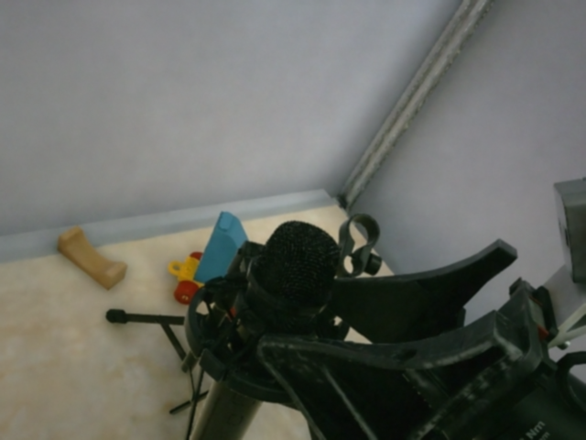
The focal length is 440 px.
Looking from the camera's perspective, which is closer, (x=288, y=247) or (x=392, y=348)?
(x=392, y=348)

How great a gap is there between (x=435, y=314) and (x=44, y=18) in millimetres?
364

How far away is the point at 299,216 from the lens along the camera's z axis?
72.1cm

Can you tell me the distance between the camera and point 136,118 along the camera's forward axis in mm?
468

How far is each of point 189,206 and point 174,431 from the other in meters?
0.305

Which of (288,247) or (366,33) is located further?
(366,33)

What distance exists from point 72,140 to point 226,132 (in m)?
0.181

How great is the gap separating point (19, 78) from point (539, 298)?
1.355ft

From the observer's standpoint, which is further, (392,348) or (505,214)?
(505,214)

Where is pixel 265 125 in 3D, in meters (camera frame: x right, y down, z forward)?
(-0.036, -0.126, 0.590)

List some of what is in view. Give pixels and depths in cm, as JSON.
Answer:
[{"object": "light wooden block", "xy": [78, 245], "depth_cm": 49.6}, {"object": "black microphone tripod", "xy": [200, 337], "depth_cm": 24.0}]

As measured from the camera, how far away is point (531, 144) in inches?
23.48

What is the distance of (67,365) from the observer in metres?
0.419

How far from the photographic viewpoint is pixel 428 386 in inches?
6.92

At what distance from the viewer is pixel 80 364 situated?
0.425 meters

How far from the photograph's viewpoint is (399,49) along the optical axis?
62.7 centimetres

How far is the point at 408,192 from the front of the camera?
754mm

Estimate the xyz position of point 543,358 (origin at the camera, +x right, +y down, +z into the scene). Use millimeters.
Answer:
(97, 53, 172)
